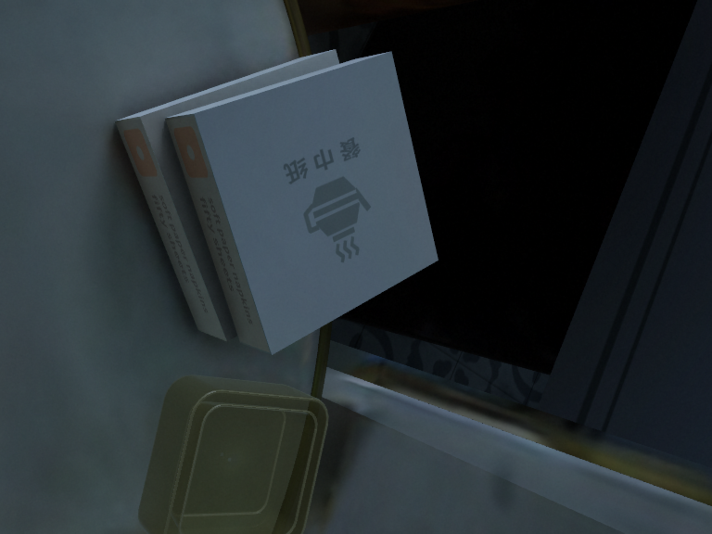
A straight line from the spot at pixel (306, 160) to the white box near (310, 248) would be 1.7 in long.
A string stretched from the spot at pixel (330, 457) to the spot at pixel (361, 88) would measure 9.4 in.
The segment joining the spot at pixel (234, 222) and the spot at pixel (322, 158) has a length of 2.3 in.
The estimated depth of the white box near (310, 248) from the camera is 13.3 in.
